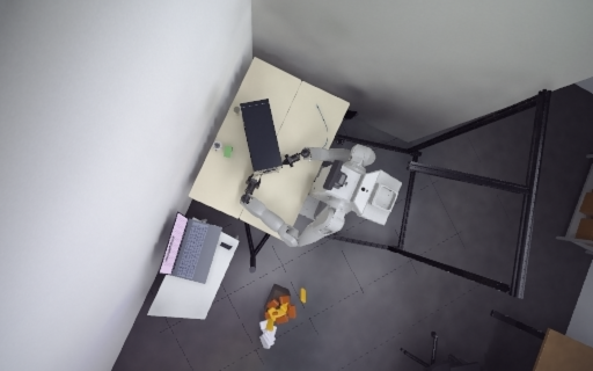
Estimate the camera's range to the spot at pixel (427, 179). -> The spot at pixel (427, 179) sits about 3.49 meters away.
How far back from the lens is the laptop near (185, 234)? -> It's 2.56 meters away.
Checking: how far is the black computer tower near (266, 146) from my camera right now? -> Depth: 2.08 meters.
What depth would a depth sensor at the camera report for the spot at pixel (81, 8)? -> 0.76 meters or so.
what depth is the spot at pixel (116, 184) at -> I'd estimate 1.36 meters.
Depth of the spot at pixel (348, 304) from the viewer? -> Around 3.34 meters.
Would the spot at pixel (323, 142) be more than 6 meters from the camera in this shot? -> no
